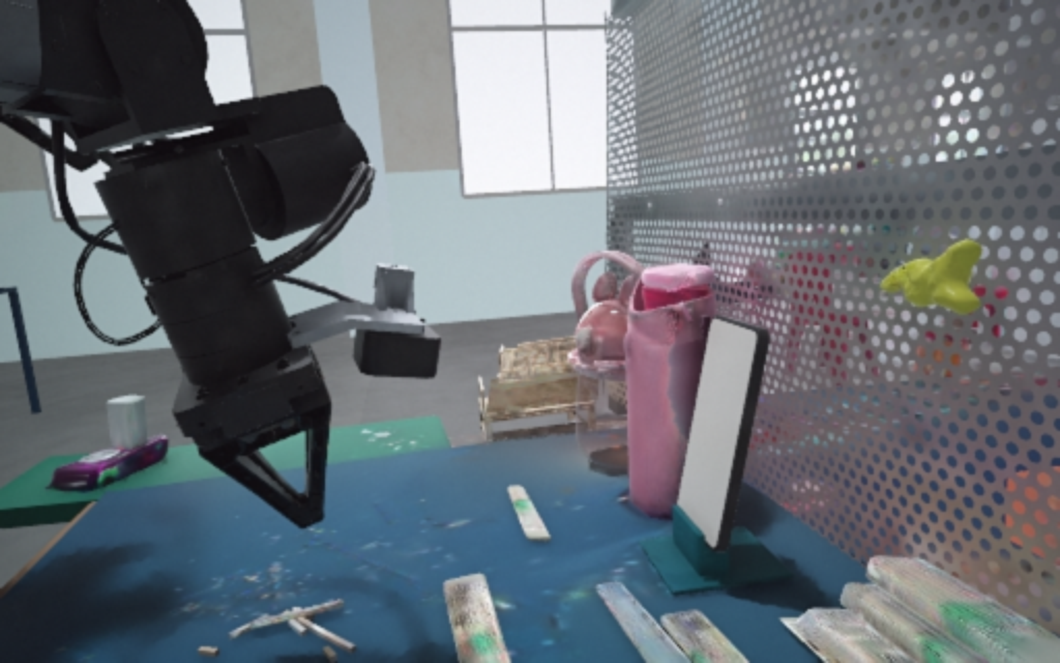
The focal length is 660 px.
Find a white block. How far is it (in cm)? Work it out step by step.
Pixel: (129, 431)
Edges: (127, 396), (127, 449)
Size in pixels = 449 - 396 = 53 px
Physical size: about 5.8 cm
Distance = focal length * physical size / size in pixels = 660 * 5.8 / 53 = 72.2 cm
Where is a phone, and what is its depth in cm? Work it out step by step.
Pixel: (742, 349)
Edges: (701, 529), (742, 321)
Size in pixels = sqrt((742 - 701)^2 + (529 - 321)^2) = 212 px
Physical size: about 14.4 cm
Distance = focal length * physical size / size in pixels = 660 * 14.4 / 212 = 44.8 cm
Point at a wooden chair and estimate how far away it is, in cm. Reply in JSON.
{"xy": [493, 419], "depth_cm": 75.6}
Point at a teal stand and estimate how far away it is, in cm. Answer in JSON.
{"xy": [744, 556], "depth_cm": 46.1}
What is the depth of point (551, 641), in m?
0.389
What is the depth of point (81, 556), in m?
0.532
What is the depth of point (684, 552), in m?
0.462
